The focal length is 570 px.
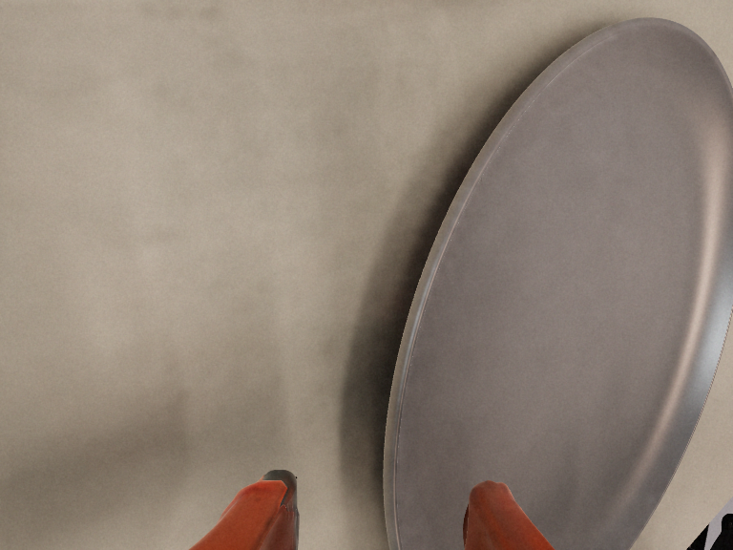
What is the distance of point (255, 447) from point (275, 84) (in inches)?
3.59

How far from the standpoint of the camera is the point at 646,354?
29.7cm

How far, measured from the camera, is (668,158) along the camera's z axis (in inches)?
10.36

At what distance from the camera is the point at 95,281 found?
0.115 m

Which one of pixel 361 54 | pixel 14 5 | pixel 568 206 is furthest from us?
pixel 568 206

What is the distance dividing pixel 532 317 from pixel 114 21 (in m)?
0.169

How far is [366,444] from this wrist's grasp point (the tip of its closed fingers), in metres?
0.059

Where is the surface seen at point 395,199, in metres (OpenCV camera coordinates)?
(0.008, -0.022, 0.162)

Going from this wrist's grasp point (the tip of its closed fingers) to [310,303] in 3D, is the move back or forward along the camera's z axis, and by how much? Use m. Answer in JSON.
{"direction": "forward", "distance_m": 0.032}

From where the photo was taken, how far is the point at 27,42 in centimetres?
9.9

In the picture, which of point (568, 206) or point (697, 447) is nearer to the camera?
point (568, 206)

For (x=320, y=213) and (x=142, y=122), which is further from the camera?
(x=320, y=213)

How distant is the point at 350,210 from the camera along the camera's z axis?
0.502 feet

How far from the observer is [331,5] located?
135 mm

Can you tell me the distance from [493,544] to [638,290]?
21.3 cm

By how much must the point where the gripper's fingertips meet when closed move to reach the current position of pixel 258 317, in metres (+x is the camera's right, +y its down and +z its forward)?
(-0.030, -0.040, 0.023)

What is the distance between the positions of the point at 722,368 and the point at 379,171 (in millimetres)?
350

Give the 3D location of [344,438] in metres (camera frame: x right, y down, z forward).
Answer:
(-0.007, 0.049, 0.171)

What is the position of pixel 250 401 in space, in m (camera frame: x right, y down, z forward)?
(-0.030, 0.032, 0.146)

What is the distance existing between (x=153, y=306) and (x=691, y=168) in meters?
0.265

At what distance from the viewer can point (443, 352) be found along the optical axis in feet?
0.618

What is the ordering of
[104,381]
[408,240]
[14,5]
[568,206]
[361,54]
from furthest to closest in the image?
[568,206]
[408,240]
[361,54]
[104,381]
[14,5]

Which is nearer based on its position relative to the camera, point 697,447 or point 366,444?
point 366,444

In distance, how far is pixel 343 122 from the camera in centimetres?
14.5

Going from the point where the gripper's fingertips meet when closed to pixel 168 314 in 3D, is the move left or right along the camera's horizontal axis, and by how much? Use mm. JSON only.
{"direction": "left", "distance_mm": 47}

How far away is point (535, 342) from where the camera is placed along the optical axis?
224 mm
